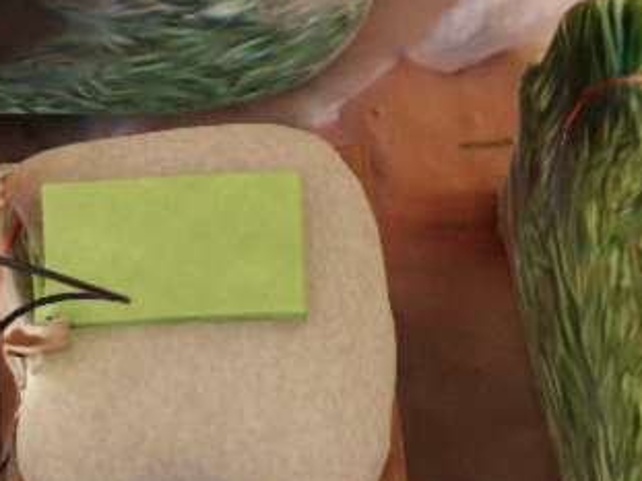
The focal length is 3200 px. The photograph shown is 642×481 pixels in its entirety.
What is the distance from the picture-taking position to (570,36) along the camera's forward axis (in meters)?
3.056

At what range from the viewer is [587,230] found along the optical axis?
2.925m

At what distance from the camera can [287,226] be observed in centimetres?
287.2

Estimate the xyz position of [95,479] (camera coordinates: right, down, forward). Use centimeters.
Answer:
(-19.3, 20.5, 273.5)

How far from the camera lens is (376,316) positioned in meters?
2.850

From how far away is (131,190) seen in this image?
9.525ft

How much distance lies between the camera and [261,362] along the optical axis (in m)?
2.802

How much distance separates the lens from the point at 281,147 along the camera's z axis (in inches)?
116.46

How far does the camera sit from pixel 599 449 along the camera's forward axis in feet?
9.482

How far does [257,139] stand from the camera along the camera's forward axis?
2963 millimetres
